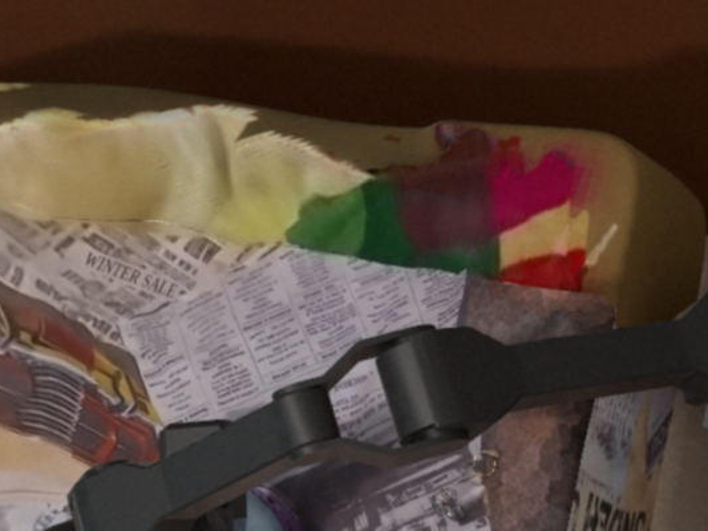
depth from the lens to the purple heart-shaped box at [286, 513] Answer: 2.40 metres
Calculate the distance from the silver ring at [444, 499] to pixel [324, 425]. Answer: 0.33 metres
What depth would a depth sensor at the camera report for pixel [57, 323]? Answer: 2.53 metres
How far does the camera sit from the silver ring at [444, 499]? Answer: 2.35 metres
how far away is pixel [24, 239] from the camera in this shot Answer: 2.56 metres
